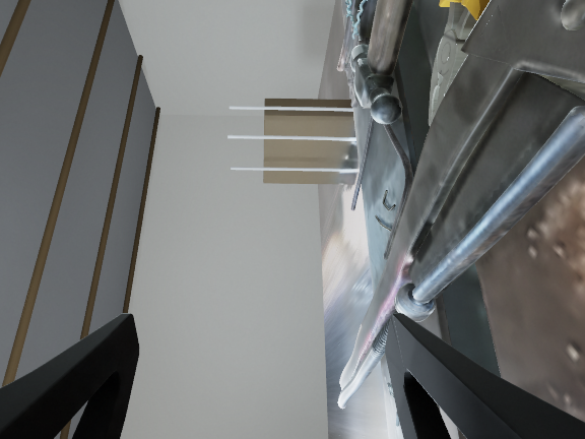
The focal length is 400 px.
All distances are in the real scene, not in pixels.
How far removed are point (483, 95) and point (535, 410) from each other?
144mm

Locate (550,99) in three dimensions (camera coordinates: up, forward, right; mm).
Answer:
(43, 149, 93)

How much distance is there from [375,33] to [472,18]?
146 mm

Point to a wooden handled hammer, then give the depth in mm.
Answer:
(366,60), 391 mm

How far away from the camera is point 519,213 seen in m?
0.173

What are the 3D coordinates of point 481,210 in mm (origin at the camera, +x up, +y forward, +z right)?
(4, 196, 90)

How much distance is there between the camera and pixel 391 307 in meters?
0.339

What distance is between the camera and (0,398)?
0.061m

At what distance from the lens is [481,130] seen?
0.601 ft

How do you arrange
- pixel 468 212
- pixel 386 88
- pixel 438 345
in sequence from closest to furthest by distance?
pixel 438 345 < pixel 468 212 < pixel 386 88

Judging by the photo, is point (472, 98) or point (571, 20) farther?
point (472, 98)

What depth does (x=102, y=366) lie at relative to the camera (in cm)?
8.3

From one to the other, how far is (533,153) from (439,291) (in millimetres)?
112

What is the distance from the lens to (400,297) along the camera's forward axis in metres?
0.284

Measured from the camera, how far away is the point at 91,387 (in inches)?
3.12

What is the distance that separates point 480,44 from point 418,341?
14.0 cm

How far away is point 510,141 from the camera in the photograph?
6.74 inches

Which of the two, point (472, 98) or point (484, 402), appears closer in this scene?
point (484, 402)
